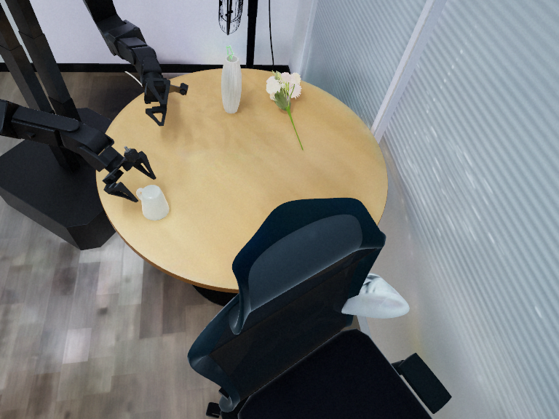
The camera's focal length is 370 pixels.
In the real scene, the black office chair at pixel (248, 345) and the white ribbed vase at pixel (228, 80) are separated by 0.878 m, point to point.
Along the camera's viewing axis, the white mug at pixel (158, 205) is 1.073 m out.
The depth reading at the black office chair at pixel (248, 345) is 0.891 m.
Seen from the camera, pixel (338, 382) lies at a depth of 0.990 m.
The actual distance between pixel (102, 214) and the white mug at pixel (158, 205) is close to 0.764 m.
